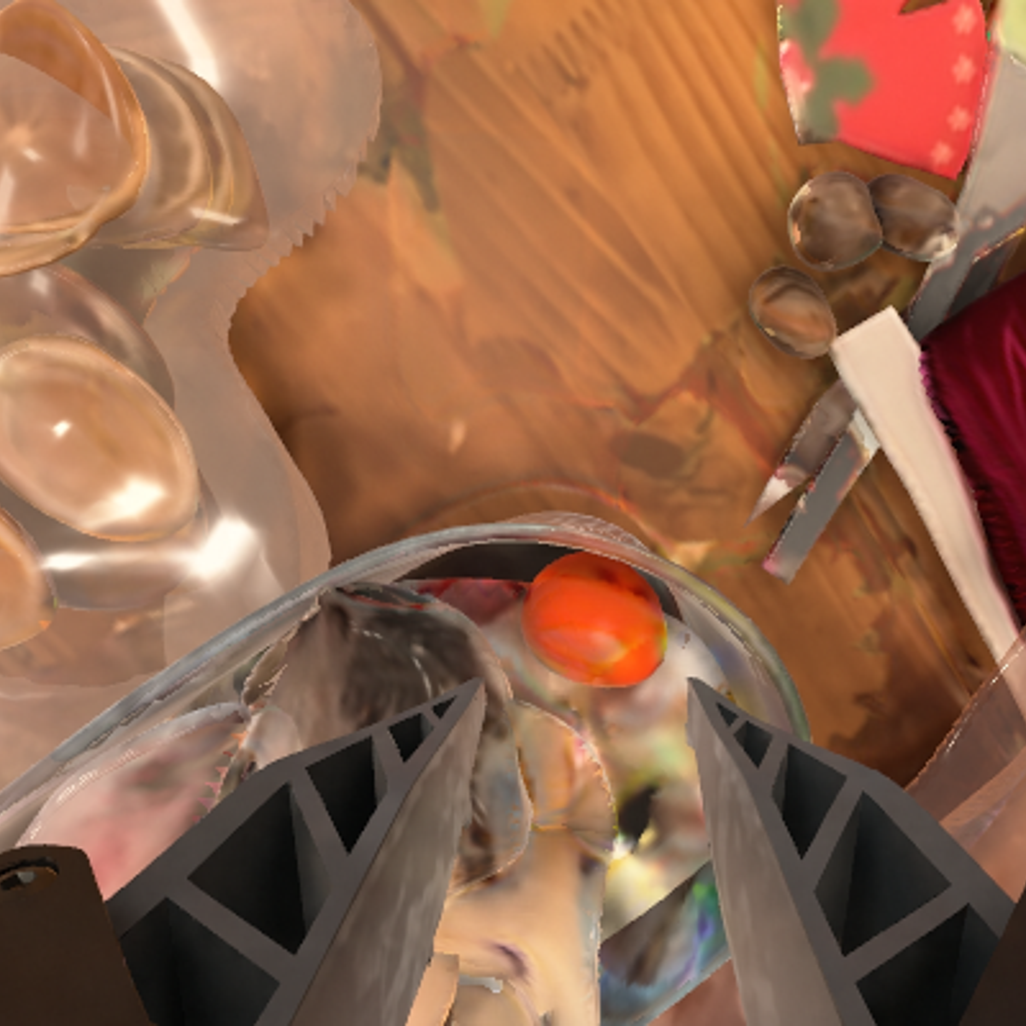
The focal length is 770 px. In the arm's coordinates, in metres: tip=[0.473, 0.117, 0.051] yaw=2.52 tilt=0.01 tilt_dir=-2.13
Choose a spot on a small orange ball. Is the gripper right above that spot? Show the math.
Small orange ball: pixel (591, 619)
Going straight down, the gripper lands at: (590, 646)
Offset right in the image ≈ -0.001 m
Offset up in the image ≈ 0.004 m
Image right, in the arm's axes = (cos(yaw), sin(yaw)) = (cos(2.52), sin(2.52)) = (-0.813, 0.582)
Image up, in the arm's axes = (-sin(yaw), cos(yaw)) = (-0.582, -0.813)
Move = offset right · image right + offset up · image up = -0.001 · (-0.813, 0.582) + 0.004 · (-0.582, -0.813) = (-0.002, -0.004) m
New position = tip + move = (0.473, 0.117) + (-0.002, -0.004) = (0.471, 0.113) m
Distance to move = √((-0.002)² + (-0.004)²) = 0.004 m
Lined up (within 0.02 m)? 0.004 < 0.02, so yes
